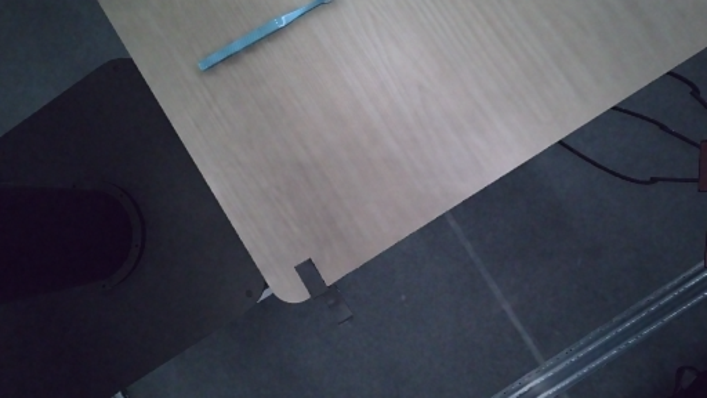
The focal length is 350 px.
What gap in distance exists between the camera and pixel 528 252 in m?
0.95

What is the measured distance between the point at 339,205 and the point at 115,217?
0.44 metres

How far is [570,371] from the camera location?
2.980 ft

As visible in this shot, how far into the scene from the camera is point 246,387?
3.321 ft

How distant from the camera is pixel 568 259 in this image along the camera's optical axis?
0.94 meters

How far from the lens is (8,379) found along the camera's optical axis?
647 mm

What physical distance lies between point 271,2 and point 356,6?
0.318 feet

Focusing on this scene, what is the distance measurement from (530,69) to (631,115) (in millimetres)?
799

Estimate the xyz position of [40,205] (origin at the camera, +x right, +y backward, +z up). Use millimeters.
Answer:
(-426, -475, -8)

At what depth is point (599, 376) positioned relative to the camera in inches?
36.20

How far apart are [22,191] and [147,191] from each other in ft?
0.58

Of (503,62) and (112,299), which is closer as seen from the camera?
(503,62)

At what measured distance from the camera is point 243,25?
0.39m

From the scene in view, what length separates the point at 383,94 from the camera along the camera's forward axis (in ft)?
1.23

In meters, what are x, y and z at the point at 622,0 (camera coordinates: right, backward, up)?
(0.272, -0.354, 0.201)

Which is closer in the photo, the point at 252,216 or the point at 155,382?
the point at 252,216

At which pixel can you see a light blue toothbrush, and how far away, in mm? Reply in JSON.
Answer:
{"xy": [207, 64], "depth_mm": 389}

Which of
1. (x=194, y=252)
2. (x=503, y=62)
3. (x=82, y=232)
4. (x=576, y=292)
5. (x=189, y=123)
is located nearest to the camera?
(x=503, y=62)
